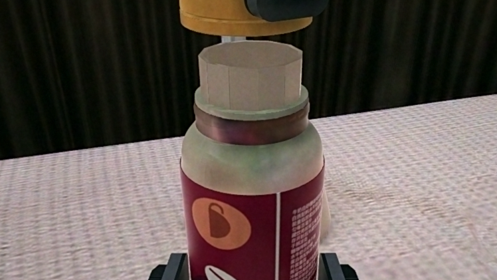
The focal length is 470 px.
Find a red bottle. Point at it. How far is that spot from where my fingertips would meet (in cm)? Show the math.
Where the fingertips would meet: pixel (253, 273), depth ≈ 20.7 cm
Red bottle: pixel (262, 206), depth ≈ 15.3 cm
Forward = object depth - fingertip depth = 15.3 - 20.7 = -5.4 cm
Right of the fingertips ≈ 0.3 cm
Down from the fingertips ≈ -3.2 cm
Distance = √(forward² + right² + down²) = √((-5.4)² + 0.3² + (-3.2)²) = 6.3 cm
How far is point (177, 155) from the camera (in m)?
0.464
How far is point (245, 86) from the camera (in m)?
0.142
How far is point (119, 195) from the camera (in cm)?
39.8
